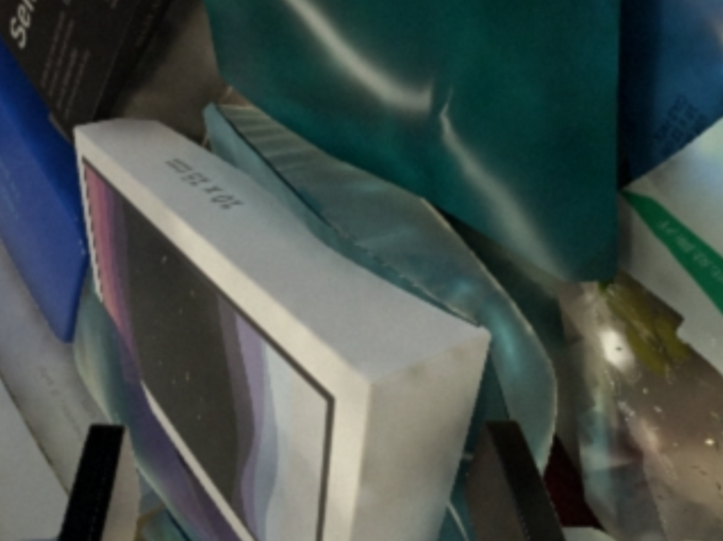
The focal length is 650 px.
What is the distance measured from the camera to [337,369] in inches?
4.36

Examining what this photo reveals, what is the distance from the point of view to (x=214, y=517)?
0.760 feet

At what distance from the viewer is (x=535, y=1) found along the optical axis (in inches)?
4.16

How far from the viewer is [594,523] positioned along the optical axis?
166 mm

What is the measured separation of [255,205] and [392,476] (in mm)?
77

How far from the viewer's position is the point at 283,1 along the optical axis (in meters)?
0.131

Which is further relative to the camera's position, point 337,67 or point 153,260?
point 153,260

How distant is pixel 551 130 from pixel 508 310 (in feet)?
0.133

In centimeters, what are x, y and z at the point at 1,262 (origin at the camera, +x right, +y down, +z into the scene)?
(-20.7, -0.7, 33.5)

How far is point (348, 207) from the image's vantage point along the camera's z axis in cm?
15.3

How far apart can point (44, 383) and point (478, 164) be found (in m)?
0.275

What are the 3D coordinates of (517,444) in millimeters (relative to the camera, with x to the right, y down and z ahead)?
(30, 32, 116)

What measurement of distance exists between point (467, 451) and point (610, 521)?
2.15 inches

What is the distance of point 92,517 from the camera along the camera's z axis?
0.298 feet

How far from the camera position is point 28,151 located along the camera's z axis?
0.853 feet
